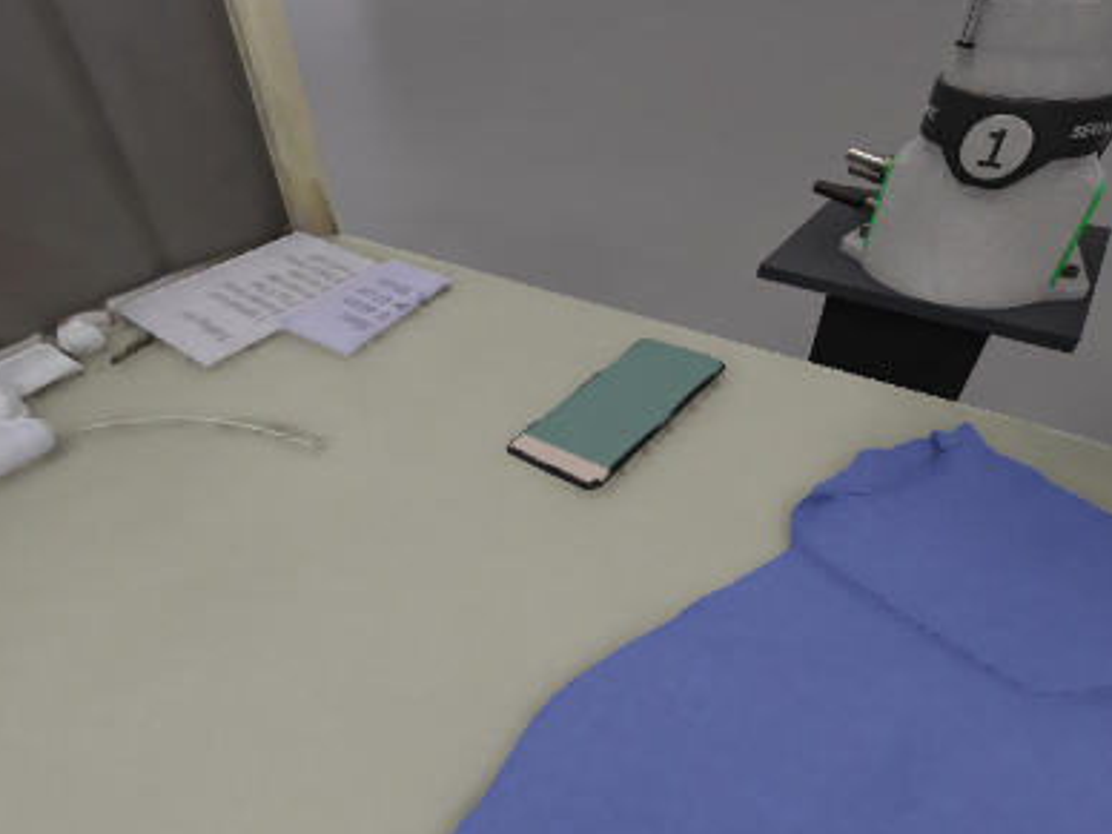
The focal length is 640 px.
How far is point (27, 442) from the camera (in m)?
0.443
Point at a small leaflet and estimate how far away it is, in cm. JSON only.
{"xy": [353, 313], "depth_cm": 57.1}
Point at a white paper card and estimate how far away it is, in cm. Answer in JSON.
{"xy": [204, 333], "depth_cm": 55.1}
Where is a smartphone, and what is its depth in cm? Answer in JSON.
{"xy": [600, 425], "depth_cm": 43.7}
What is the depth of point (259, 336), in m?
0.557
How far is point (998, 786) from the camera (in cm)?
25.7
